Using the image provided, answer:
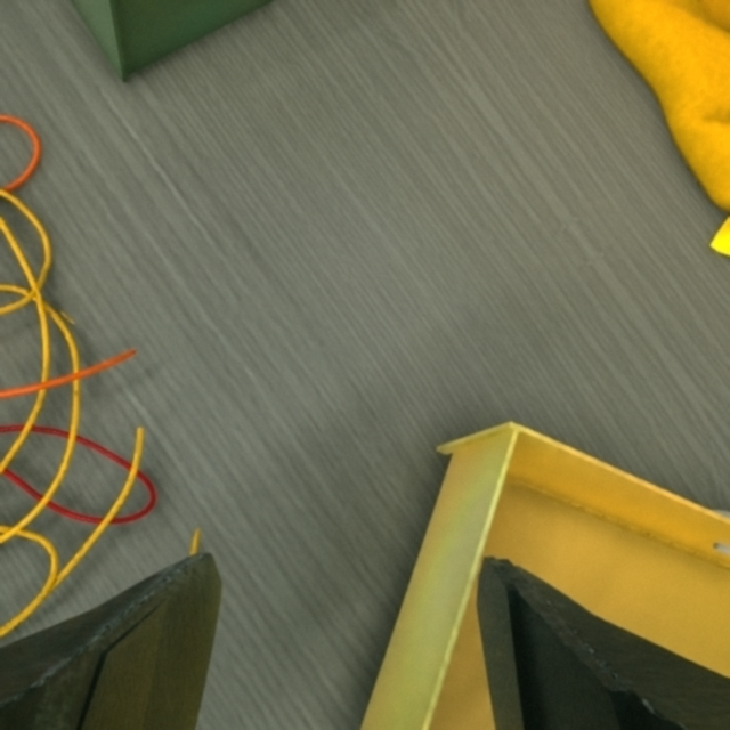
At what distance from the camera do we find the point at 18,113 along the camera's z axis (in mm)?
247

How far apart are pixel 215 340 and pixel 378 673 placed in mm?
125

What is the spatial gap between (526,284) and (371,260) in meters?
0.062

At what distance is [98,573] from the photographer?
0.221 meters

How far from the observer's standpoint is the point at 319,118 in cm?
27.0

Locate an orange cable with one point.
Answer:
(124,356)

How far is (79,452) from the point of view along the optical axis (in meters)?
0.228

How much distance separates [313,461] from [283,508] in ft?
0.061

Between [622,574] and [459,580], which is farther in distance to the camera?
[622,574]

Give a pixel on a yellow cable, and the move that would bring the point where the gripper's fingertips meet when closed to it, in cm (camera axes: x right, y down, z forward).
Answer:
[17,619], offset (-9.4, 3.5, 6.6)

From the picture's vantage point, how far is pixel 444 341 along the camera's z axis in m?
0.260

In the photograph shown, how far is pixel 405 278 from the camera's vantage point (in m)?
0.263

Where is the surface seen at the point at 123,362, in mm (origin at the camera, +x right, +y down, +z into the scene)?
(-81, -1, 236)

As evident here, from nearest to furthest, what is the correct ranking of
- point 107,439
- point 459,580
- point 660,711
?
point 660,711 → point 459,580 → point 107,439

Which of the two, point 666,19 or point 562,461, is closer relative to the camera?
point 562,461

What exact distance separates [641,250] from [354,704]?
0.203 metres

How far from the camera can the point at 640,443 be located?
267mm

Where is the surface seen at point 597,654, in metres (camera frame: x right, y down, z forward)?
(0.026, 0.033, 0.079)

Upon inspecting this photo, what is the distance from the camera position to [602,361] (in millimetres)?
271
